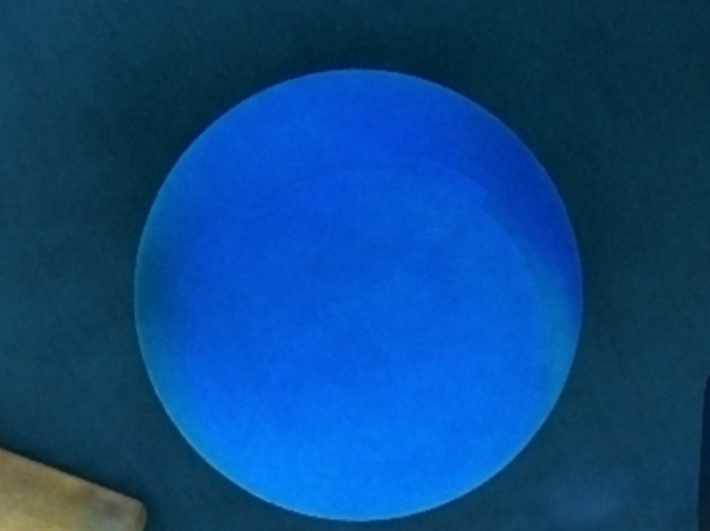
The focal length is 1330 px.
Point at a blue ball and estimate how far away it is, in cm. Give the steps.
Position in the image: (392, 353)
Edges: (358, 70), (358, 521)
Size in the image = 521 - 70 = 451 px
Actual size ≈ 6.0 cm
Depth = focal length × actual size / size in the image = 1330 × 6.0 / 451 = 17.7 cm
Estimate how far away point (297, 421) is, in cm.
16.5
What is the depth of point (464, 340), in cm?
16.4
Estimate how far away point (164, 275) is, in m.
0.174
